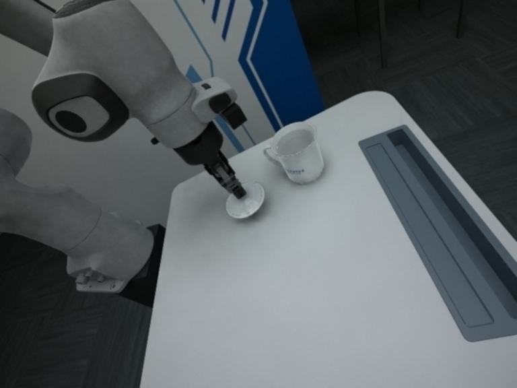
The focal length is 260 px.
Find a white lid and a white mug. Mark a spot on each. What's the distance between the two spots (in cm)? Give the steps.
White lid: pixel (252, 206), depth ≈ 50.8 cm
White mug: pixel (303, 167), depth ≈ 50.3 cm
Gap in the image plane ≈ 12.5 cm
Depth gap = 50.8 - 50.3 = 0.5 cm
Total distance = √(gap in the image plane² + depth gap²) = √(12.5² + 0.5²) = 12.5 cm
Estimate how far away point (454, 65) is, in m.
1.60
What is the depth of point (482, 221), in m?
0.37
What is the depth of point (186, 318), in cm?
47.6
